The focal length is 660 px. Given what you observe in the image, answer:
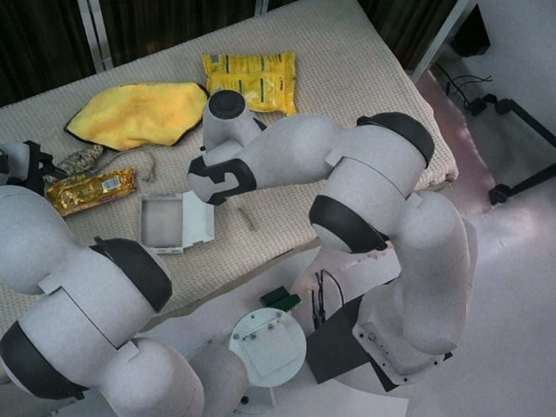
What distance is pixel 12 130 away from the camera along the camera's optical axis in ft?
5.074

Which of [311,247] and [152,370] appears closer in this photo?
[152,370]

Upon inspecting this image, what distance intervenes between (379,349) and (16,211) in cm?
90.4

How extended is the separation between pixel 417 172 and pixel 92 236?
0.839 m

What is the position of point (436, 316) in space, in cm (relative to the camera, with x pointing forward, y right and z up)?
(108.9, 26.1, -17.8)

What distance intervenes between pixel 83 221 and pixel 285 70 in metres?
0.609

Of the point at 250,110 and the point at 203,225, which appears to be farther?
the point at 250,110

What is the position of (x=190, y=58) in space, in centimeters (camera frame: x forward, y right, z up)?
(166.6, -22.1, 37.8)

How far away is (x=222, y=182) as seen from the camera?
44.97 inches

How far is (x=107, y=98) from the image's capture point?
1.542m

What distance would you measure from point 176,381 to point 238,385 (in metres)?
0.252

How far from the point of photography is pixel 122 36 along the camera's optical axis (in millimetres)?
1968

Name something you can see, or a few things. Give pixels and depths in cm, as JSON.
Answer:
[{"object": "gold foil package", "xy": [73, 197], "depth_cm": 146.2}, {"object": "chair", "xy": [500, 192], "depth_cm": 241.9}, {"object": "yellow cloth", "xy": [132, 108], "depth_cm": 155.7}]

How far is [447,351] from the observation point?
44.31 inches

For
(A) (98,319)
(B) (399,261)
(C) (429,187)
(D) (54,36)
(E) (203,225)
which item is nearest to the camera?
(A) (98,319)

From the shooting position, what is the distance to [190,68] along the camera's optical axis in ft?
5.433

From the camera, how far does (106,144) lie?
1.539m

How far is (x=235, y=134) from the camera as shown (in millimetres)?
1242
